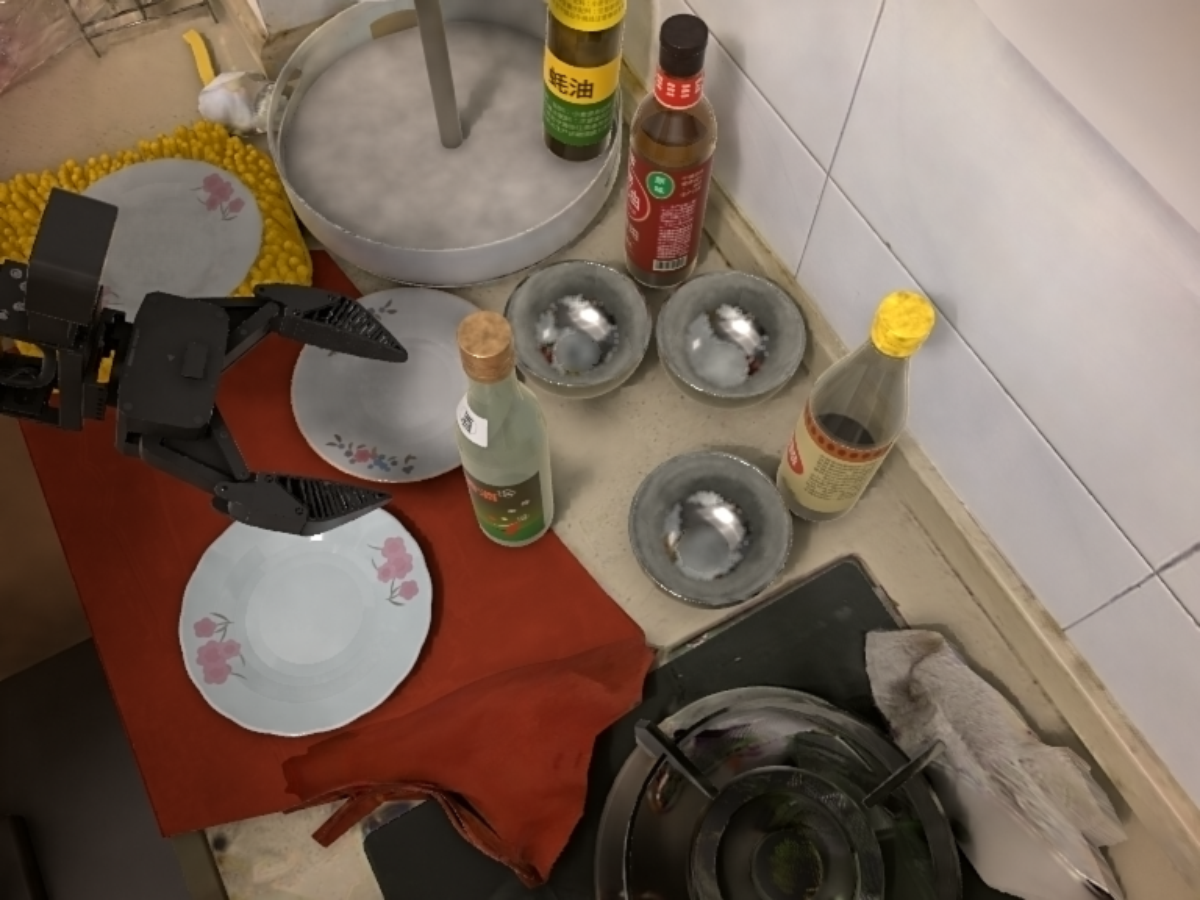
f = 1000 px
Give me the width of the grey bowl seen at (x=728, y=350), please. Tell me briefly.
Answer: Just about 11.3 cm.
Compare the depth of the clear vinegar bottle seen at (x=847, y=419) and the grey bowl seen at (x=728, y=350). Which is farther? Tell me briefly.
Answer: The grey bowl, by depth.
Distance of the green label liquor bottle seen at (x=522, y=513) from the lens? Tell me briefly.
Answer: That's 66.5 cm.
